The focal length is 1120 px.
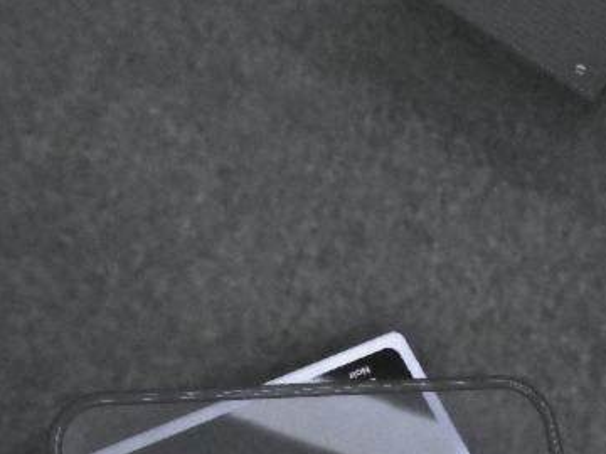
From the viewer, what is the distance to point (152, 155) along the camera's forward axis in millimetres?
352

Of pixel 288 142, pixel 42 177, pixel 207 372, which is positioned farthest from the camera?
pixel 288 142

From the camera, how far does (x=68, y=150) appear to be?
1.140 feet

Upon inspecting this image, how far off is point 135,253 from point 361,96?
0.317ft

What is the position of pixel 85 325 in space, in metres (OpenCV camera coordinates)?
(-0.063, 0.028, 0.320)

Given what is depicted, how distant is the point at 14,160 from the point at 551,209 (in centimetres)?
17.2

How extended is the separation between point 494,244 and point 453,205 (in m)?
0.018

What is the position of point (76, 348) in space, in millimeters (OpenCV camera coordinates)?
(-64, 35, 316)

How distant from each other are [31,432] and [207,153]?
4.15 inches

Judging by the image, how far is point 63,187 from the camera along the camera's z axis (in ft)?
1.118

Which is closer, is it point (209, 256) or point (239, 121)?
point (209, 256)

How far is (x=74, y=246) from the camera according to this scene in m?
0.332

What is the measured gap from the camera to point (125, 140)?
0.353 meters

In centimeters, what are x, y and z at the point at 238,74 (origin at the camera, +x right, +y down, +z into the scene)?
(-2.2, -5.0, 37.3)

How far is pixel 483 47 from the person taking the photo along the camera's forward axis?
0.396 m

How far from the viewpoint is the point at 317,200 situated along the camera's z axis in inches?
13.94

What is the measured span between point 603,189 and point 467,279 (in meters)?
0.062

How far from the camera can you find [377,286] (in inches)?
13.49

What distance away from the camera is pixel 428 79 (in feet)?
1.261

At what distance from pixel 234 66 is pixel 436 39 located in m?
0.073

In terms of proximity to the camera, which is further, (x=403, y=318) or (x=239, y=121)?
(x=239, y=121)

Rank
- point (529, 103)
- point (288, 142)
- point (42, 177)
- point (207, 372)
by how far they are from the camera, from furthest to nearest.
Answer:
point (529, 103), point (288, 142), point (42, 177), point (207, 372)
